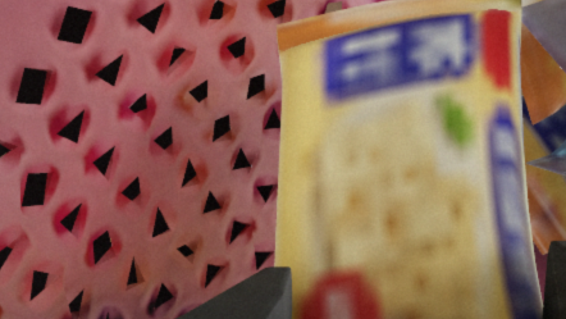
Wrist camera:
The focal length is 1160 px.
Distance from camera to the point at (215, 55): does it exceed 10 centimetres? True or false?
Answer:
True.
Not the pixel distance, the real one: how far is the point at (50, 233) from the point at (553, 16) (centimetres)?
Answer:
Straight line: 10.6 centimetres.
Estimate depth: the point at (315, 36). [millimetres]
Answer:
About 166 millimetres.
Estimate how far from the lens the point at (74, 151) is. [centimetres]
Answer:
The depth is 20.7 centimetres.
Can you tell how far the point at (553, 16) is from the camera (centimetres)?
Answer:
It's about 22.9 centimetres away.
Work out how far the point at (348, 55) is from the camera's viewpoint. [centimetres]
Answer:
Close to 15.3 centimetres.
